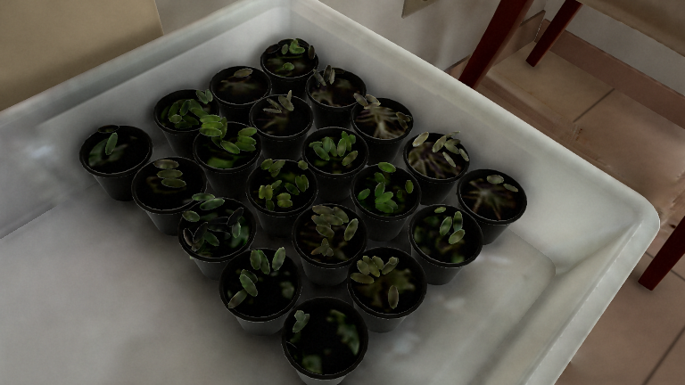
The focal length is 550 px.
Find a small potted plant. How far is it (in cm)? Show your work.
Location: (274, 206)
Edge pixels: (259, 221), (299, 161)
Size in the image = sqrt((299 - 259)^2 + (221 - 161)^2) = 72 px
Physical size ≈ 5.9 cm
Distance = focal length * physical size / size in the image = 550 * 5.9 / 72 = 45.1 cm
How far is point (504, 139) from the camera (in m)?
0.457
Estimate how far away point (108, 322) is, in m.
0.401
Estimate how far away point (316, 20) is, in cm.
53.6
